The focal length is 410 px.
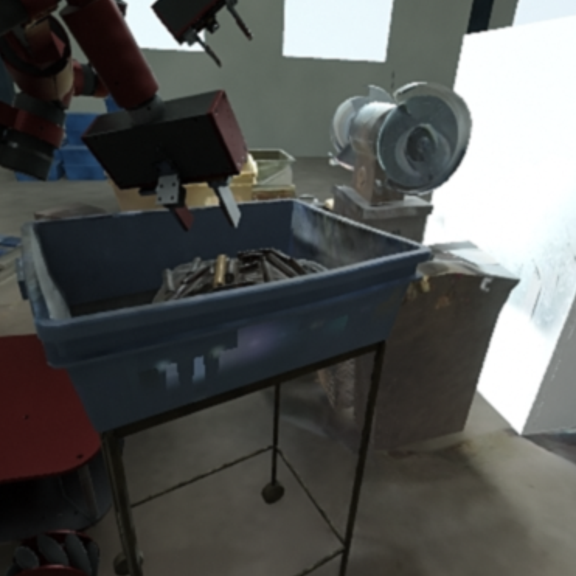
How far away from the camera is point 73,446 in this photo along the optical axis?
2.827 feet

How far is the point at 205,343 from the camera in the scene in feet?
1.409

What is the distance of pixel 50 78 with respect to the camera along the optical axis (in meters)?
0.439

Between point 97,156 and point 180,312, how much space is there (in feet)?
0.699

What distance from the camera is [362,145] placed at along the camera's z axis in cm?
122.9

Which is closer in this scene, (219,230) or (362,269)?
(362,269)

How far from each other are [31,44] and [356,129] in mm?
1016

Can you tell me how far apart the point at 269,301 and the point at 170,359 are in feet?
0.391

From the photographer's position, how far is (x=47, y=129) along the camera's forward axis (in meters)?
0.555

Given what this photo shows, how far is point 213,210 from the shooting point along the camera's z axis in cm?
71.9

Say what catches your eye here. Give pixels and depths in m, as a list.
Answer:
- grey grinder (424, 135): 1.043 m
- blue bin (93, 267): 0.649 m
- metal stand (134, 555): 0.518 m

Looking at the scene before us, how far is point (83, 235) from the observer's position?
625 mm

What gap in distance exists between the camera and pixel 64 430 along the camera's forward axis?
0.898m

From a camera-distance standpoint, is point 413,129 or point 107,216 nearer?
point 107,216

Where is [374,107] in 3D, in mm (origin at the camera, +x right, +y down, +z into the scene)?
(258, -536, 1213)

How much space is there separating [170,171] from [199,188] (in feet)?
2.850

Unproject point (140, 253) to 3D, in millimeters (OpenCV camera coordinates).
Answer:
(-247, -58, 680)

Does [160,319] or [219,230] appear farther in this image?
[219,230]
